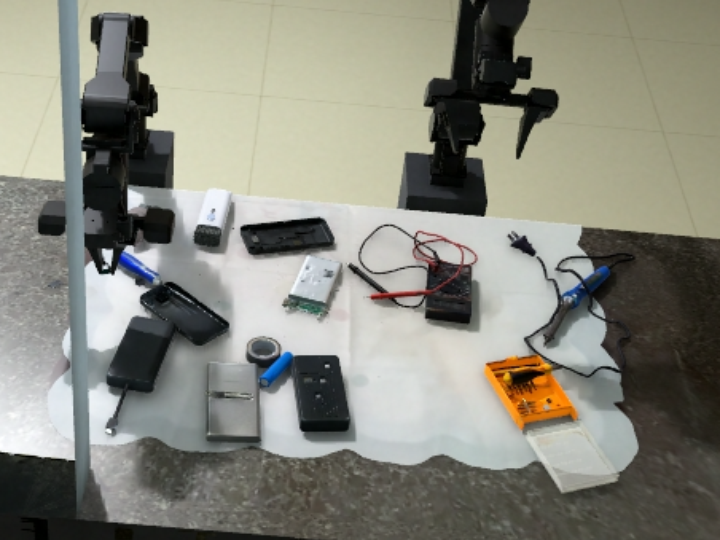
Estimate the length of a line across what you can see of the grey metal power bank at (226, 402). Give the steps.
True span ≈ 7.3 cm
Endpoints: (207, 402), (259, 402)
Span in the image = 259 − 207 = 52 px
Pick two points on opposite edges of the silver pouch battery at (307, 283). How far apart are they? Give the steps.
True span ≈ 6.0 cm
Endpoints: (294, 280), (331, 291)
Span in the image = √((331 − 294)² + (291 − 280)²) = 39 px
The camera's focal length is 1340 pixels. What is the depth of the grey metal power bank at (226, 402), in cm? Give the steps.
Distance from the camera = focal length × true span ÷ span in the image = 1340 × 7.3 ÷ 52 = 188.1 cm
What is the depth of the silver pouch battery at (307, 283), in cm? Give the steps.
Distance from the camera = focal length × true span ÷ span in the image = 1340 × 6.0 ÷ 39 = 206.2 cm
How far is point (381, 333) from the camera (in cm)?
201.3
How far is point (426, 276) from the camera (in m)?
2.135
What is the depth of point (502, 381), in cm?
194.6
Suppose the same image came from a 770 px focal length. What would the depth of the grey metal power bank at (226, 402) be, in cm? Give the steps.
Distance from the camera = focal length × true span ÷ span in the image = 770 × 7.3 ÷ 52 = 108.1 cm
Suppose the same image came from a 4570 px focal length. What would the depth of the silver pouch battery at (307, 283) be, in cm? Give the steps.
Distance from the camera = focal length × true span ÷ span in the image = 4570 × 6.0 ÷ 39 = 703.1 cm
